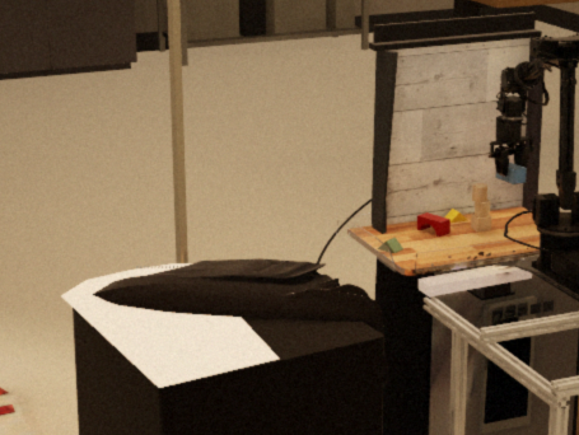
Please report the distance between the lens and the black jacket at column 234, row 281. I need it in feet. 7.9 feet
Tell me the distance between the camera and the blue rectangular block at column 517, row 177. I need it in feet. 8.3 feet
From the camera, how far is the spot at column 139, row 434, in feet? 7.2 feet
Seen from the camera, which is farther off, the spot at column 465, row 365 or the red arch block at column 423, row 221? the red arch block at column 423, row 221
